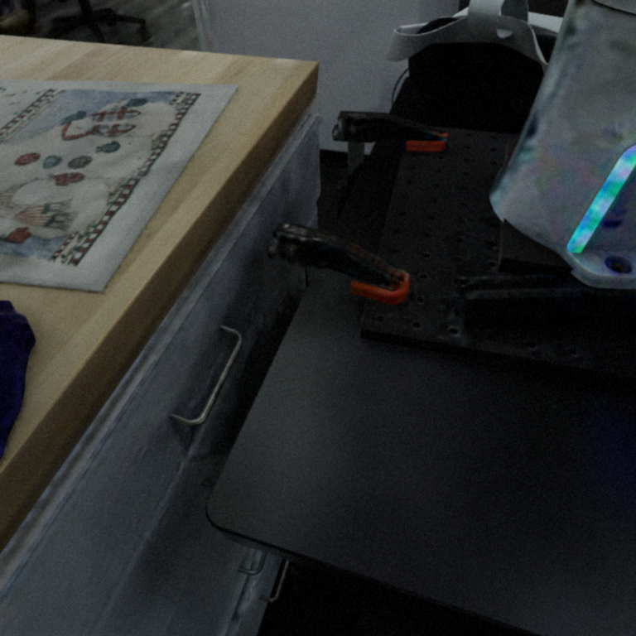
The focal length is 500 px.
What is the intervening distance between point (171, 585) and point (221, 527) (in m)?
0.303

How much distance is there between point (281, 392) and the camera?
32.3 cm

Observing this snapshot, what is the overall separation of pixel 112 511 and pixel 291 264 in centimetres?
22.8

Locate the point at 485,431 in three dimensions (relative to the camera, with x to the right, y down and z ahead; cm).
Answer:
(10.0, 6.8, 30.0)

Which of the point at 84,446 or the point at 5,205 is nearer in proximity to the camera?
the point at 84,446

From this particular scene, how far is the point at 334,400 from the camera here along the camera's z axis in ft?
1.044

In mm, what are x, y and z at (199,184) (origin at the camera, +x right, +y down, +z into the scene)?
(-108, -121, 454)

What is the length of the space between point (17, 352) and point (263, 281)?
312 mm

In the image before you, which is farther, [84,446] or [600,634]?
[84,446]

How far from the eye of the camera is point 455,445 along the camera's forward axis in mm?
294

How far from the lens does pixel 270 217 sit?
56.5cm

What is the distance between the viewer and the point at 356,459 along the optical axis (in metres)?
0.290

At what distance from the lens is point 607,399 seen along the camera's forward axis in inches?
12.31

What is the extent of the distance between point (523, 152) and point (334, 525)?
273 mm

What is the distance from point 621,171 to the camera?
11.20 inches

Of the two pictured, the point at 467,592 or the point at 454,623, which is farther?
the point at 454,623

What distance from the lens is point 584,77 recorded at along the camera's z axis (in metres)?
0.287
